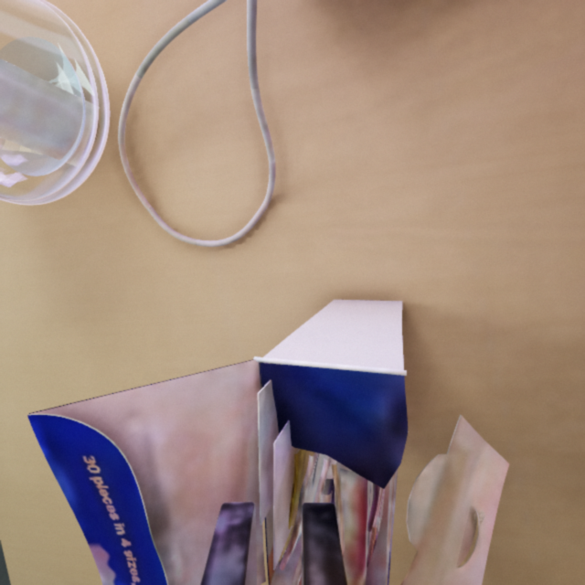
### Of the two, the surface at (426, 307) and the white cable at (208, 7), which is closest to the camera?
white cable at (208, 7)

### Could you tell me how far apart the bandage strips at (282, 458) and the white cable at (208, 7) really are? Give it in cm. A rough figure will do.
16

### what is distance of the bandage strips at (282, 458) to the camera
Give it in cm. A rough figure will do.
10

